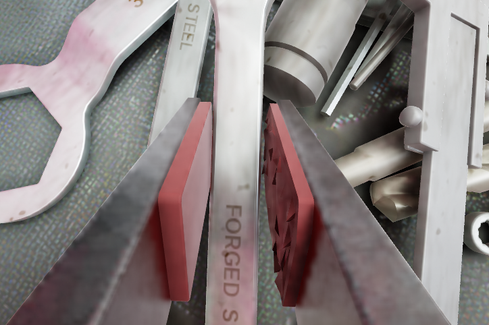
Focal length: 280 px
L/R offset from the fingertips to the large hex ring wrench @ [100, 30]: 2.0 in to the left
tool tip to the steel caliper @ [445, 81] along axis: 0.7 in
jaw alignment to the steel caliper @ [445, 81]: 2.5 in to the right / 0.5 in up
remaining stroke from fingertips to the large hex ring wrench @ [100, 30]: 1.4 in
Wrist image vertical direction from the gripper's centerline for the large hex ring wrench @ [100, 30]: Up
